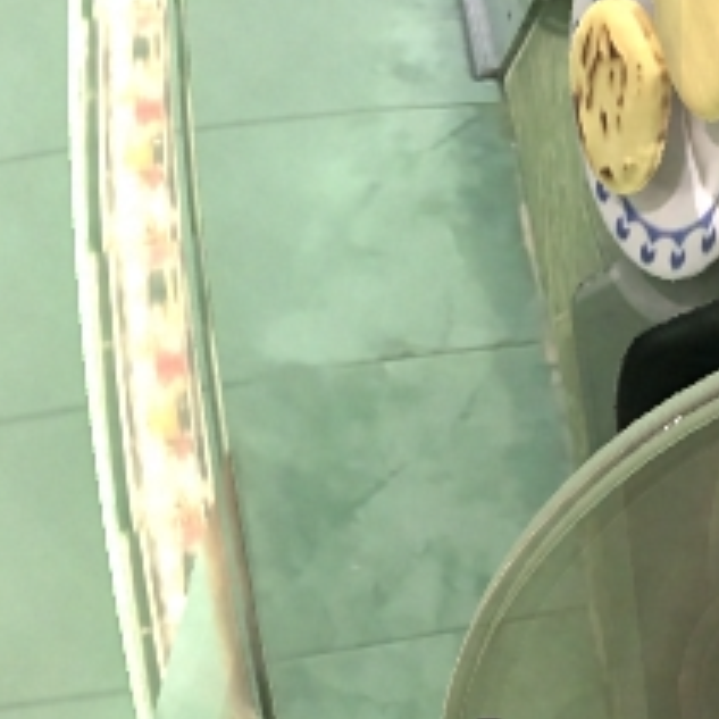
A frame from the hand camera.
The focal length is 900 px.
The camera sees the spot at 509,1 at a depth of 63.9 cm.
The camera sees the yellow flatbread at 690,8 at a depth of 34.9 cm.
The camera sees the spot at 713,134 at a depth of 38.9 cm.
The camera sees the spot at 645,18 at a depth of 40.8 cm.
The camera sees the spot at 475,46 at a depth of 69.8 cm.
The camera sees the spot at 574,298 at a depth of 60.2 cm.
